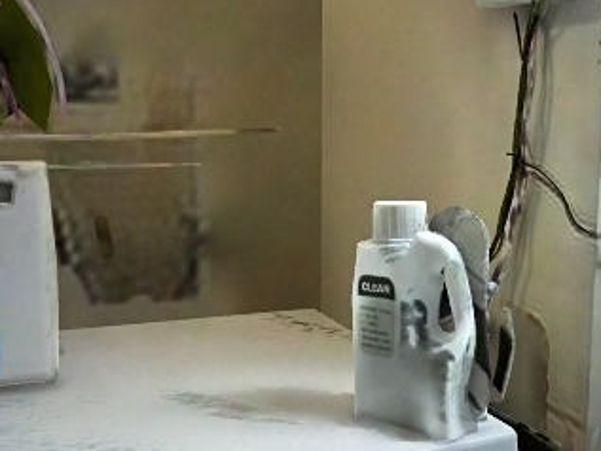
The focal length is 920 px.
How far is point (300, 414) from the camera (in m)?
0.993
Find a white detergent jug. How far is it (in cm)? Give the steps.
Location: (450, 387)
Edges: (434, 216), (434, 437)
Span in the image = 437 − 216 = 221 px
True span ≈ 22.4 cm
Distance from the camera = focal length × true span / span in the image = 920 × 22.4 / 221 = 93.2 cm
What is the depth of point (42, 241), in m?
1.082
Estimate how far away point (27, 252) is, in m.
1.075
